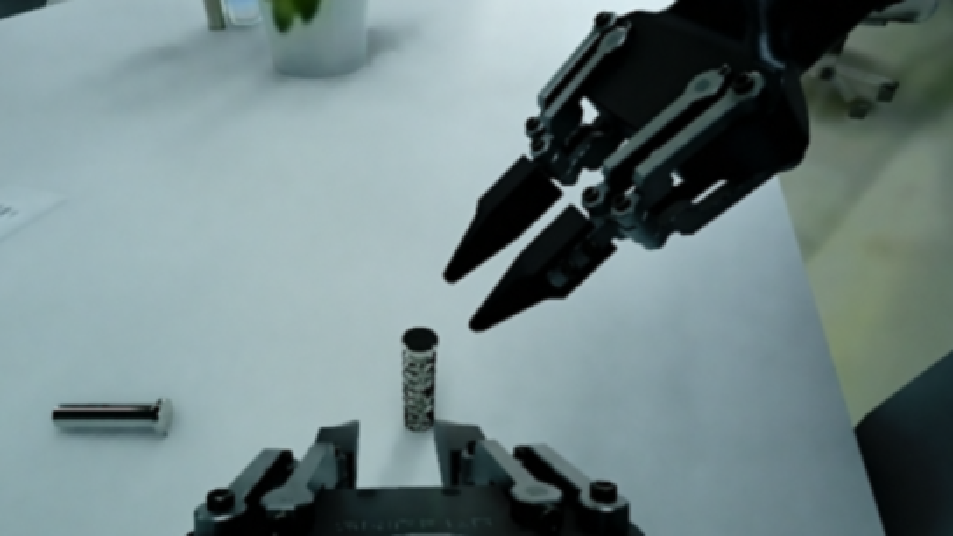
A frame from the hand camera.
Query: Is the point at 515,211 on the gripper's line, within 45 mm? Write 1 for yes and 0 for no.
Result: 0
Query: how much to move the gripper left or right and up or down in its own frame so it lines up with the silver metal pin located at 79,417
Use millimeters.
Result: left 159, down 14
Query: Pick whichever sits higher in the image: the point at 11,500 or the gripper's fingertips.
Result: the gripper's fingertips
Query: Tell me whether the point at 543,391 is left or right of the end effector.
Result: right
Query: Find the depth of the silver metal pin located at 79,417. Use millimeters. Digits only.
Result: 296
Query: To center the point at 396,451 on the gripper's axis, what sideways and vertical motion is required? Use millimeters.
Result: right 2, down 28
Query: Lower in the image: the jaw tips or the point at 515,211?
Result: the jaw tips
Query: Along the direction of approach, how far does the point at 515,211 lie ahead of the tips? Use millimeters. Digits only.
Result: 6
